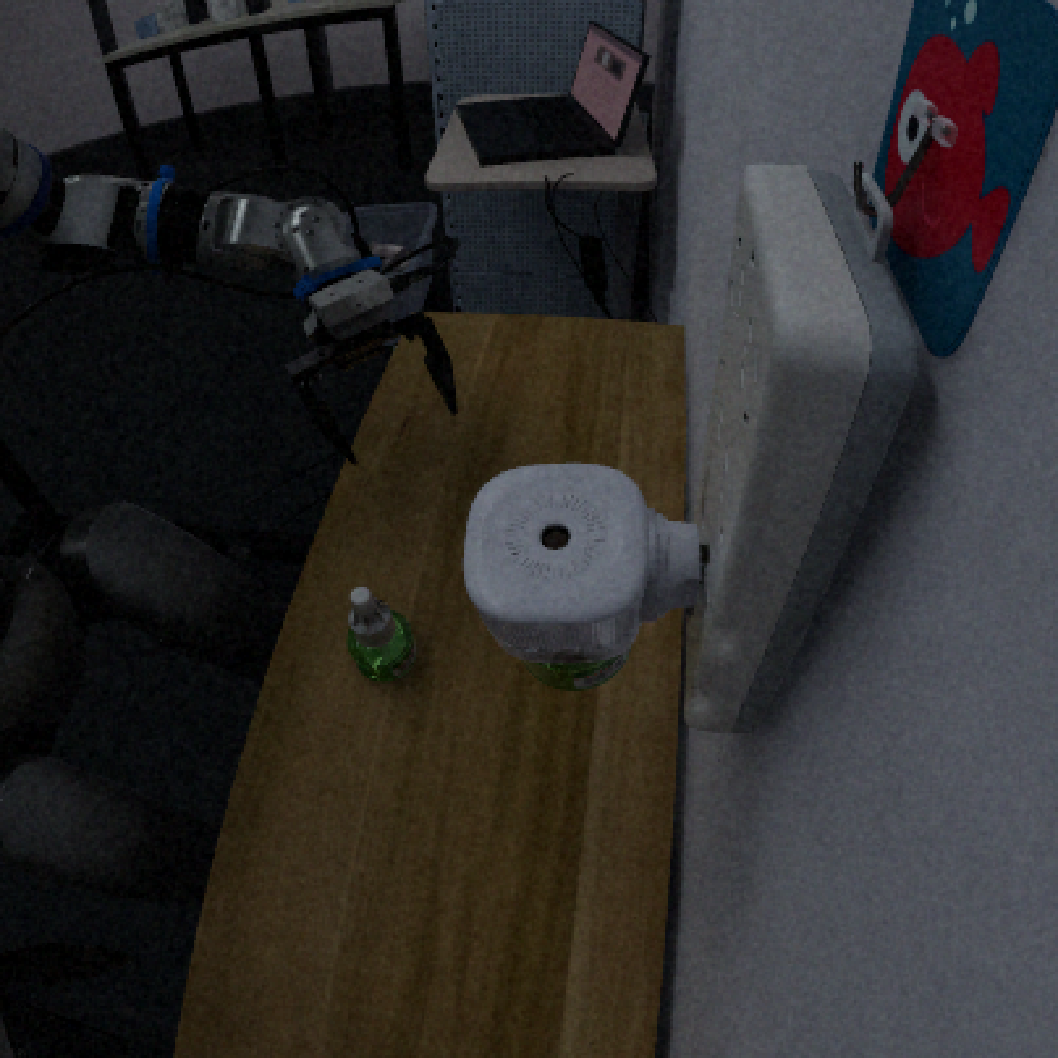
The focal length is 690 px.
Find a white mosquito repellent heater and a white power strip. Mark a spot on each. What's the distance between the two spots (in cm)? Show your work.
White mosquito repellent heater: pixel (661, 561), depth ≈ 20.2 cm
White power strip: pixel (794, 514), depth ≈ 14.4 cm
Difference across the image ≈ 2.3 cm
Depth difference = 20.2 - 14.4 = 5.8 cm
Distance = √(difference across the image² + depth difference²) = √(2.3² + 5.8²) = 6.2 cm
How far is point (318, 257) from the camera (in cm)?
43.3
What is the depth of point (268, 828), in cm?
40.6
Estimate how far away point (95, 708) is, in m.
1.134
